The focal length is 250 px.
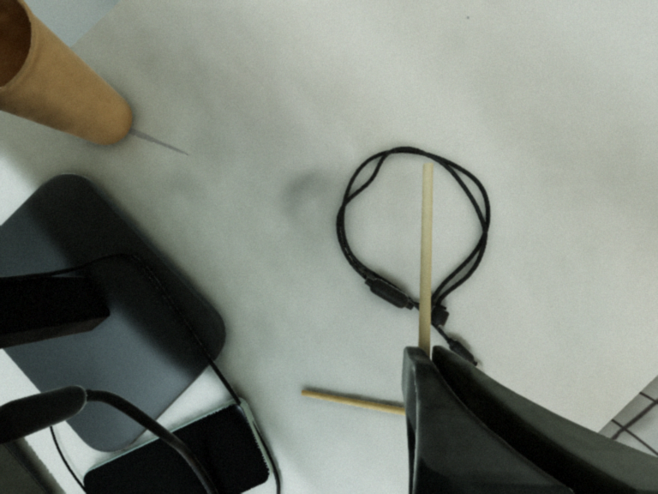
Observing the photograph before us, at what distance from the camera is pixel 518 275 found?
21.9 cm

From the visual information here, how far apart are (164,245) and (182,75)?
166 millimetres

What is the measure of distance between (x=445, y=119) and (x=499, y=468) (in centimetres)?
25.5

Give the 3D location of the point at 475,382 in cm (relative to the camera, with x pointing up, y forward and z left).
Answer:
(-4.3, 7.8, -4.6)

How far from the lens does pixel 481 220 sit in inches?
8.59

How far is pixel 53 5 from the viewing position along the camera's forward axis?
51.9cm

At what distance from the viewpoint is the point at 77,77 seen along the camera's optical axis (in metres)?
0.182

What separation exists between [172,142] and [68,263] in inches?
5.61

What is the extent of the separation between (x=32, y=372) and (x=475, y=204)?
1.385ft

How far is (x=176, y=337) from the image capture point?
214 millimetres

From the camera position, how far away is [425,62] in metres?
0.231

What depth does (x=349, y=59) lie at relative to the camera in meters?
0.234

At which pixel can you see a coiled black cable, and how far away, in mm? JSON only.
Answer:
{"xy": [385, 288], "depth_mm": 209}

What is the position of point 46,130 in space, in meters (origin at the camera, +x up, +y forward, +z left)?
(0.114, 0.241, 0.277)

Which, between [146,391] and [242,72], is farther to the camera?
[242,72]

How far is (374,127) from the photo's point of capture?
0.755 ft

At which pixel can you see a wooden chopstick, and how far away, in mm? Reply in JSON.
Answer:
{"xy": [425, 226], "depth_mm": 106}
